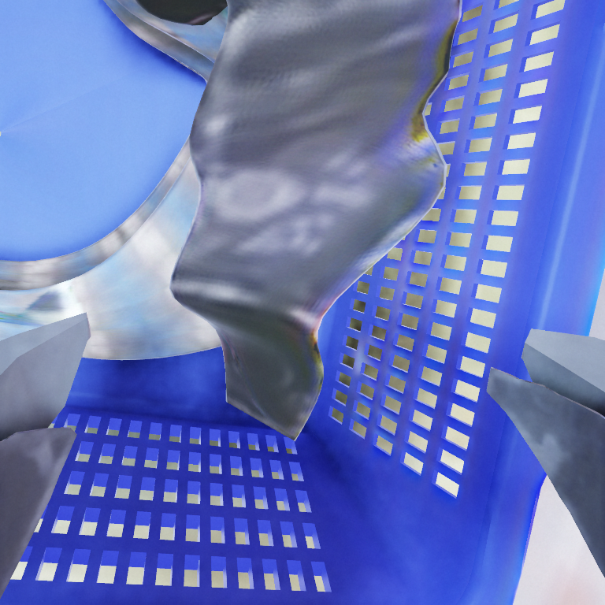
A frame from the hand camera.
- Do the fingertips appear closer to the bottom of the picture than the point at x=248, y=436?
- Nope
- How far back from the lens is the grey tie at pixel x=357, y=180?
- 6.9 inches
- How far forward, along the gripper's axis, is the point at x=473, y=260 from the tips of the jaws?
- 2.8 inches
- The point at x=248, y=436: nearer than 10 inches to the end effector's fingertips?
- Yep
